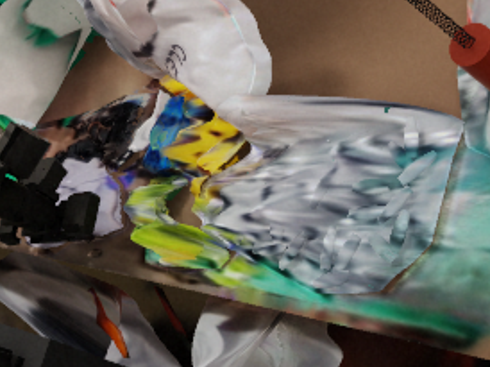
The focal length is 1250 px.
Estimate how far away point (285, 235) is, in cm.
162.8
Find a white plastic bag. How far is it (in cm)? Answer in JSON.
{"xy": [22, 38], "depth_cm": 197.4}
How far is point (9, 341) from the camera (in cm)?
190.8
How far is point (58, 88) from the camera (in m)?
2.03
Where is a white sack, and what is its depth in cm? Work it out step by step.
Location: (206, 45)
Edge pixels: (148, 1), (270, 85)
Size in pixels = √((270 − 148)² + (85 − 1)²) = 148 px
Real size ≈ 21.1 cm
Depth = focal length × real size ÷ size in pixels = 1250 × 21.1 ÷ 148 = 178.2 cm
